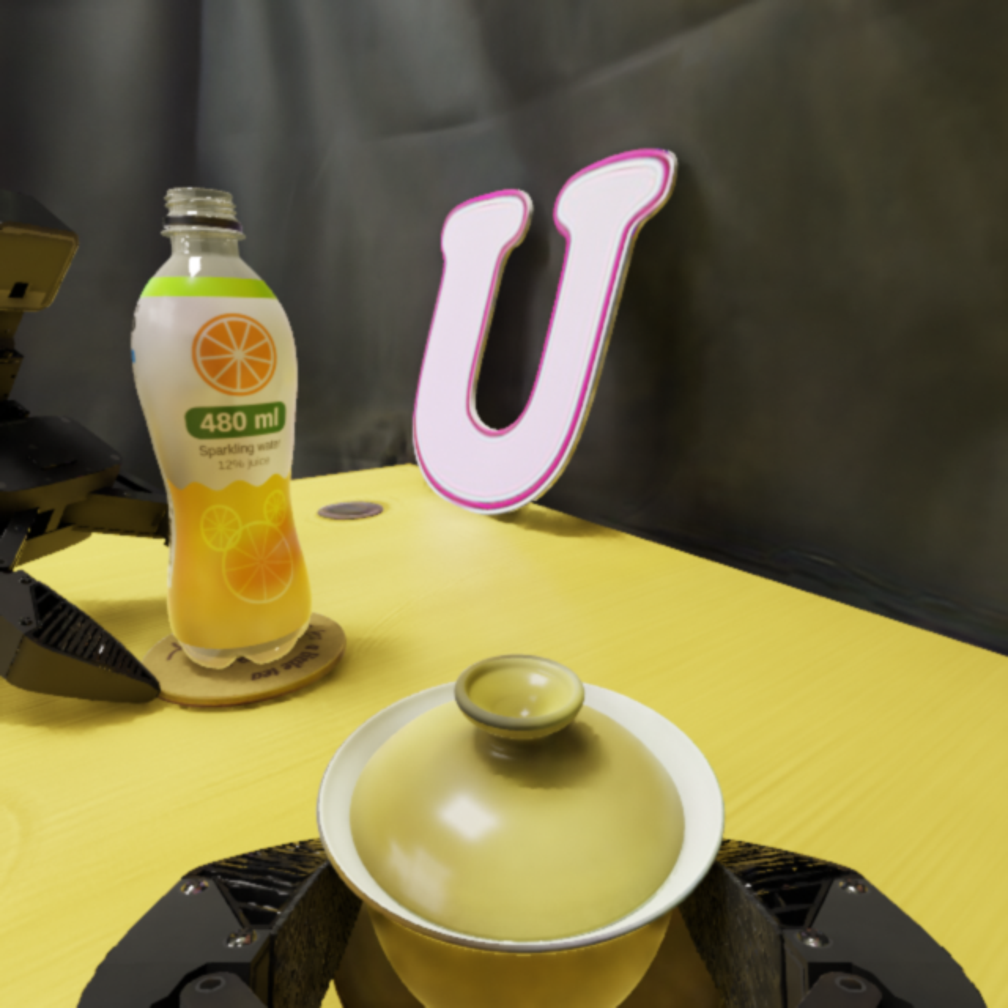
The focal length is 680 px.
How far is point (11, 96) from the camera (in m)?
0.758
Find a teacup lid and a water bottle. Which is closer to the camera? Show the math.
Teacup lid: pixel (548, 807), depth ≈ 14.0 cm
Water bottle: pixel (222, 437), depth ≈ 28.3 cm
Comparison: 14.0 < 28.3
Answer: teacup lid
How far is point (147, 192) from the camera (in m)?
0.820
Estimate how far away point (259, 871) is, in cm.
13.7
